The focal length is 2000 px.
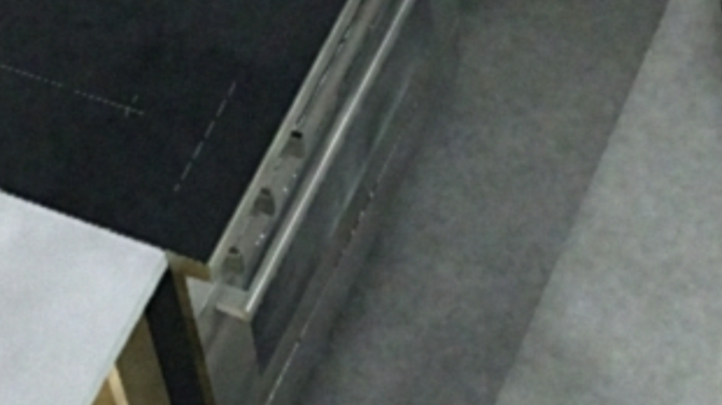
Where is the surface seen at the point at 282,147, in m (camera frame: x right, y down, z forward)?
(-0.098, -0.068, 2.492)

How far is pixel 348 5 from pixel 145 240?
0.420 meters

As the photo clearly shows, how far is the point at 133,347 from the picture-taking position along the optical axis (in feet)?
8.394

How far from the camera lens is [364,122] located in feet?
9.739

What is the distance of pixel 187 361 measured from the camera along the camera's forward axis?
8.655 ft

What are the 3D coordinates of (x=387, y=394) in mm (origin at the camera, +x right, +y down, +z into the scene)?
(42, 305, 3183)

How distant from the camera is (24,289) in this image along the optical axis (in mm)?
2355

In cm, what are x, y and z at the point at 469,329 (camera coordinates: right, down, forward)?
(17.4, 20.4, 323.8)

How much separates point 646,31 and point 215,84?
1252 mm

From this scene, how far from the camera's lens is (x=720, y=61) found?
3492mm

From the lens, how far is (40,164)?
244.4cm

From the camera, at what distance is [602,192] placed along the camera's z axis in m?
3.364

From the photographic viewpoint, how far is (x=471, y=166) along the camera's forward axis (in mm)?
3400

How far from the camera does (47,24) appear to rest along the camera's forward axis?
2.557m

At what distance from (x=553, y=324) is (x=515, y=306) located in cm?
6.8
